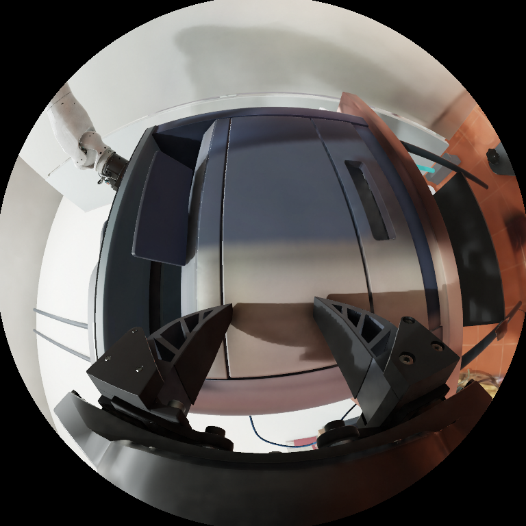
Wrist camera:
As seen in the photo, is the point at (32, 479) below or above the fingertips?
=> below
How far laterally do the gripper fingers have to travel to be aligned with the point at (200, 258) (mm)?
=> left 54 mm
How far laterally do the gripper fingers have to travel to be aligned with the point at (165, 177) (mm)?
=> left 100 mm
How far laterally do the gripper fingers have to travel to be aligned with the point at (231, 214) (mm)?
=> left 32 mm
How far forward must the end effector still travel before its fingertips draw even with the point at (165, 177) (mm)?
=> 49 mm
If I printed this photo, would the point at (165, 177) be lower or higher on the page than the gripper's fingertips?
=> higher
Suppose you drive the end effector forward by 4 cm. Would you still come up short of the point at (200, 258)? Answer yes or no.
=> no
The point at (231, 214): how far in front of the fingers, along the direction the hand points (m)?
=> 0.04 m
